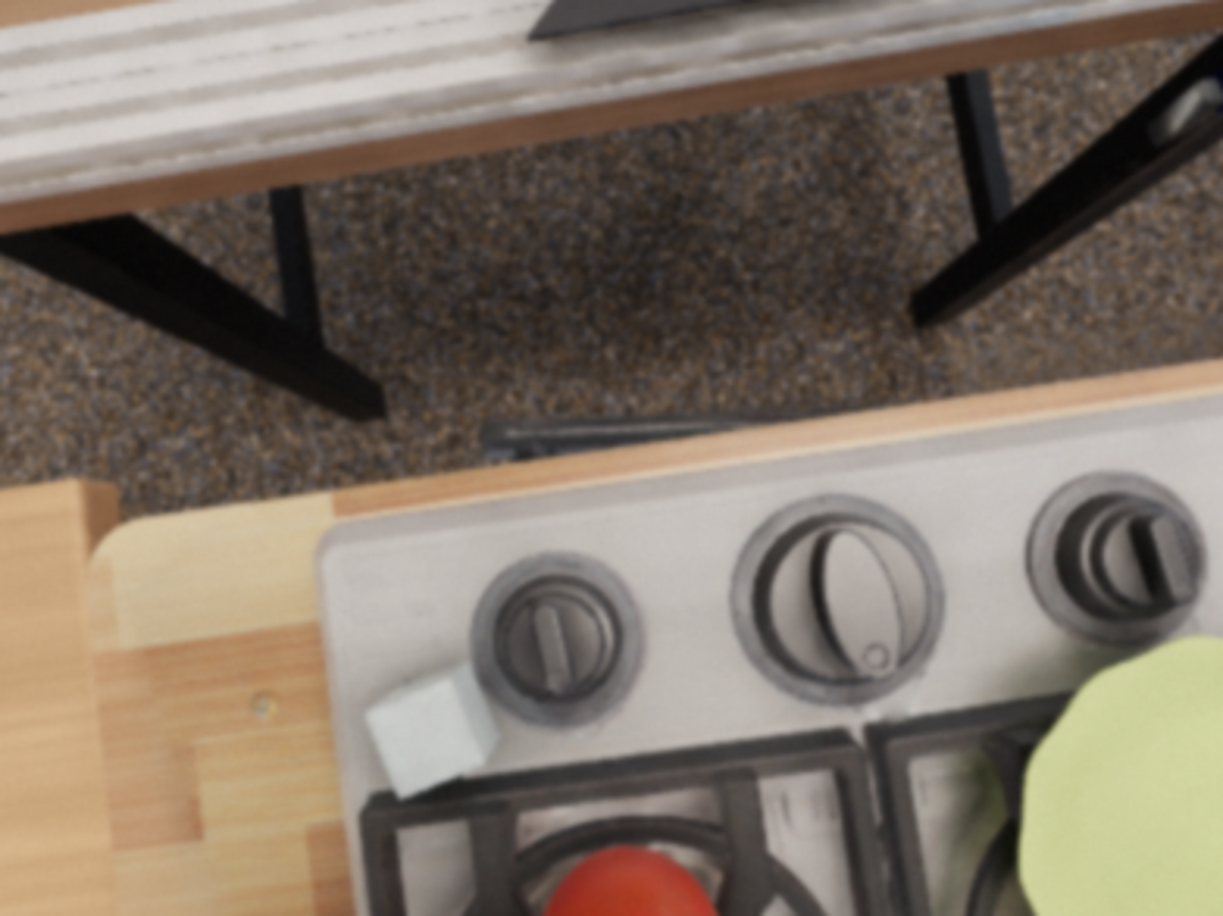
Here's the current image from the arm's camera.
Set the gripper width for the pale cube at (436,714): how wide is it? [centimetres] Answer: about 3.0 centimetres
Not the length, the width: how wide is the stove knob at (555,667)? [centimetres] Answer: about 3.5 centimetres
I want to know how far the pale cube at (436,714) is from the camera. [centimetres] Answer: about 17.8 centimetres
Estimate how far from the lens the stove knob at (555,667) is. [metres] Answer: about 0.180 metres
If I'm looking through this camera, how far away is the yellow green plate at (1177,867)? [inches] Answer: about 6.8 inches
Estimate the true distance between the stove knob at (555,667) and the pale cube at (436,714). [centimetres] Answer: about 3.1 centimetres
